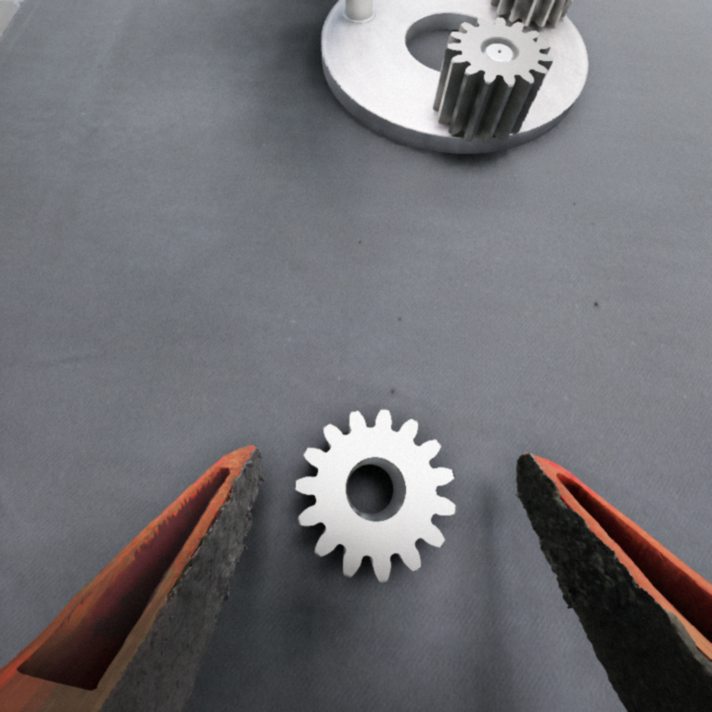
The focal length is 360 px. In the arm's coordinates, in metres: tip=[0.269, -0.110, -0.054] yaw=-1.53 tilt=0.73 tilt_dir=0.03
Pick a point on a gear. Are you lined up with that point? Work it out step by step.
Gear: at (492, 93)
Going straight down, the gripper lands at: (381, 460)
Error right in the picture ≈ 0.040 m
Error up in the picture ≈ 0.140 m
Picture right, in the arm's axes = (cos(yaw), sin(yaw)) = (cos(-1.53), sin(-1.53)) = (0.041, -0.999)
Picture up, in the arm's axes = (-sin(yaw), cos(yaw)) = (0.999, 0.041)
Move = error right × picture right + error up × picture up = 0.040 × (0.041, -0.999) + 0.140 × (0.999, 0.041) = (0.142, -0.034) m
New position = tip + move = (0.269, -0.110) + (0.142, -0.034) = (0.411, -0.144) m
Distance to move = √(0.142² + (-0.034)²) = 0.146 m
Lined up (within 0.02 m)? 0.146 ≥ 0.02, so no
